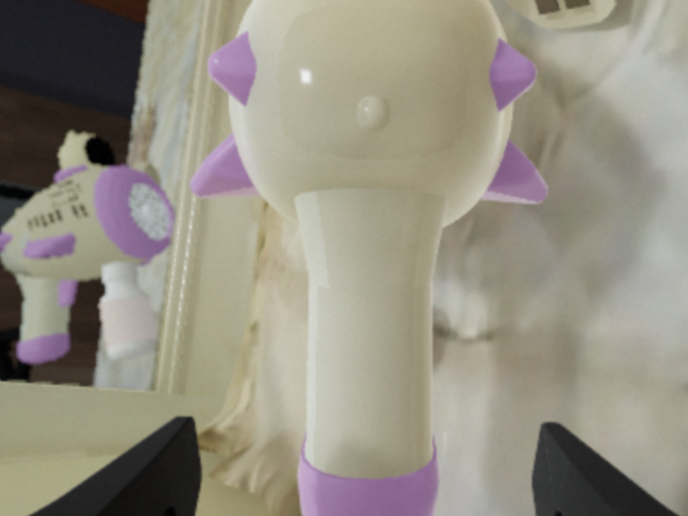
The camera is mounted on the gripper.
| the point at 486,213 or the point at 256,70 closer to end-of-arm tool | the point at 256,70 |
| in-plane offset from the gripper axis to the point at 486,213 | right 3.9 cm, then down 1.3 cm |
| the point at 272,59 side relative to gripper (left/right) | left |
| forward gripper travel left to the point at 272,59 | 4.3 cm |
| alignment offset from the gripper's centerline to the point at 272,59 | left 1.8 cm, then up 5.7 cm |
